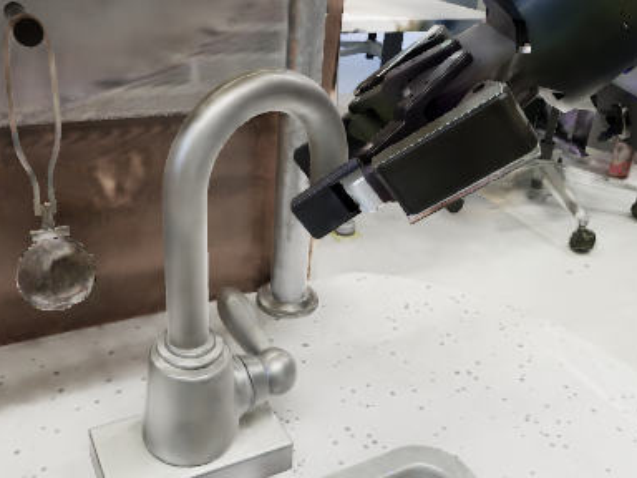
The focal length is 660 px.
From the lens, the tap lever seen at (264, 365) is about thirty-three centimetres away.
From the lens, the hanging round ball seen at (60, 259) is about thirty-four centimetres away.
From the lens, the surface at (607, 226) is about two hundred three centimetres away.
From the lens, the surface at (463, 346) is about forty-five centimetres away.
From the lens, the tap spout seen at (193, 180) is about twenty-six centimetres away.
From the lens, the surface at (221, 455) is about thirty-two centimetres away.
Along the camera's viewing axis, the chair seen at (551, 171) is two hundred five centimetres out.
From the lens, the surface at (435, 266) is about one hundred seventy-two centimetres away.
